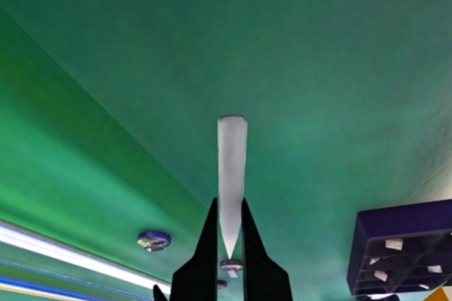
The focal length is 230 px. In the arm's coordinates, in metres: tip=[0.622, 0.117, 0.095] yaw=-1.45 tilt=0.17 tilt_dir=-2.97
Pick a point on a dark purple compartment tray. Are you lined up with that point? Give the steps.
Dark purple compartment tray: at (418, 252)
Where the gripper would land: (229, 108)
Error right in the image ≈ 0.220 m
Error up in the image ≈ -0.196 m
Image right, in the arm's axes = (cos(yaw), sin(yaw)) = (cos(-1.45), sin(-1.45)) = (0.121, -0.993)
Image up, in the arm's axes = (-sin(yaw), cos(yaw)) = (0.993, 0.121)
Move = error right × image right + error up × image up = 0.220 × (0.121, -0.993) + (-0.196) × (0.993, 0.121) = (-0.168, -0.242) m
New position = tip + move = (0.622, 0.117) + (-0.168, -0.242) = (0.454, -0.125) m
Distance to move = √((-0.168)² + (-0.242)²) = 0.295 m
Lined up (within 0.02 m)? 0.295 ≥ 0.02, so no
